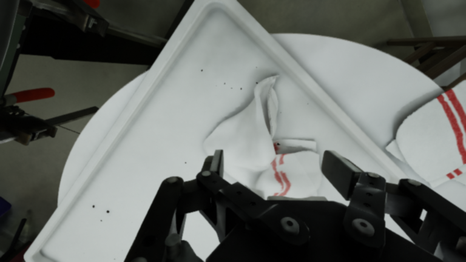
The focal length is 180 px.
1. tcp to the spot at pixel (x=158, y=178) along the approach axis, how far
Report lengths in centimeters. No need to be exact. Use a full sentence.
Counting only the direction the gripper points, the spot at pixel (x=158, y=178) is ahead of the jaw tips by 14 cm.
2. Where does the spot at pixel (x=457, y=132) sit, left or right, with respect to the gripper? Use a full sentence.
Measured against the claw, the spot at pixel (x=457, y=132) lies right.
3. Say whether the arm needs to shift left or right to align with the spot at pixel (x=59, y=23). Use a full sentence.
Aligning the TCP with the spot at pixel (x=59, y=23) requires a shift to the left.
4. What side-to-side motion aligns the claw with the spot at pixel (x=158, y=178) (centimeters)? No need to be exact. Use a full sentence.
Lining my fingers up with the spot at pixel (x=158, y=178) takes a sideways move of 17 cm left.
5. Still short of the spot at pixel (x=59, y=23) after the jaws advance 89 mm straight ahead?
yes
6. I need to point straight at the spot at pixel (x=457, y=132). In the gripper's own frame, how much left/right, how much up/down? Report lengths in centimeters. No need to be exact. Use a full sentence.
The sideways and vertical offset from the gripper's axis to the spot at pixel (x=457, y=132) is 33 cm right and 2 cm down.
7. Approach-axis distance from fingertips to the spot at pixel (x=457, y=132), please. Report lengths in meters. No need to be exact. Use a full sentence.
The axial distance from the jaws to the spot at pixel (x=457, y=132) is 0.13 m.
